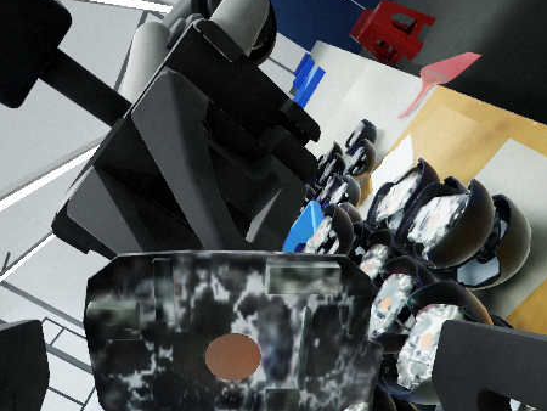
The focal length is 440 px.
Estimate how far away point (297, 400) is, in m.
0.090
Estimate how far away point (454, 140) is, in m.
0.581
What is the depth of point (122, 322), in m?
0.081
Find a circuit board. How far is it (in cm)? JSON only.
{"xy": [308, 332], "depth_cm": 8.4}
